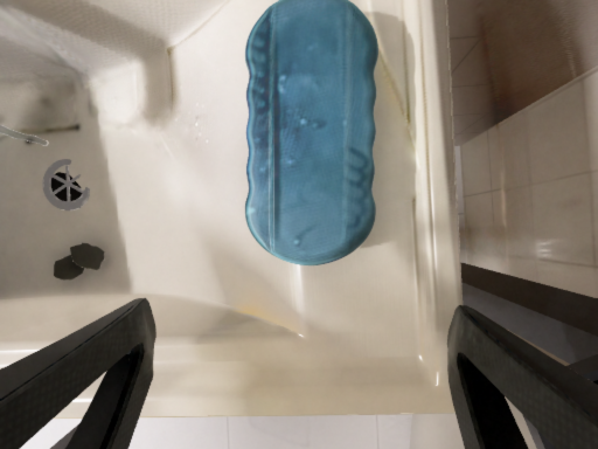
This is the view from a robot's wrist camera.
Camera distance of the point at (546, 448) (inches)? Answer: I'd estimate 7.2 inches.
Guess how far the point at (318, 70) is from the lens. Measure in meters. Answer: Roughly 0.156 meters.
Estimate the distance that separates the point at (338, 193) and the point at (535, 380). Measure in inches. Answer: Just about 4.3 inches.
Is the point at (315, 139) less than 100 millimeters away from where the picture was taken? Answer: No.
